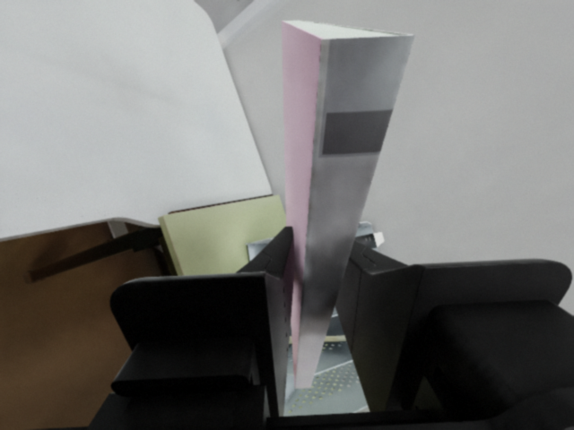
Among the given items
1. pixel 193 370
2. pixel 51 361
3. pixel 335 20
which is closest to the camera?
pixel 193 370

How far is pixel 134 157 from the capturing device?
0.319m

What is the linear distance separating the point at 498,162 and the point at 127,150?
710 mm

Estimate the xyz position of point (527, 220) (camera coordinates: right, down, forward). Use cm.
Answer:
(51.9, 1.3, 45.1)

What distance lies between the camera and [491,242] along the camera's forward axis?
0.483 meters

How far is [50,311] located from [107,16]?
0.846 m

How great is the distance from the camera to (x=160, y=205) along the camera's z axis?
33.4cm

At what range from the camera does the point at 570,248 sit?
0.432 meters

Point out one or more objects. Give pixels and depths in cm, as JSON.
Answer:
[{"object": "book", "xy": [345, 73], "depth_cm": 2.6}]

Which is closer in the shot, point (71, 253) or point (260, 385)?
point (260, 385)

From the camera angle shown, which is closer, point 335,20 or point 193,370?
point 193,370

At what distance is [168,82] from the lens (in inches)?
16.52

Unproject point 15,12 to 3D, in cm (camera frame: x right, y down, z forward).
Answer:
(-31.9, -23.9, 24.6)

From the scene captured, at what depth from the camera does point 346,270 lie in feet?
0.234

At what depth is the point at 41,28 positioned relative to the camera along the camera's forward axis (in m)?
0.264

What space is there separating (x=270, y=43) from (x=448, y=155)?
57.0cm

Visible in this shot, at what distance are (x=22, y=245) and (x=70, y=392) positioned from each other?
0.484 metres

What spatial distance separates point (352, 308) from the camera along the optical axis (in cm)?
7.0
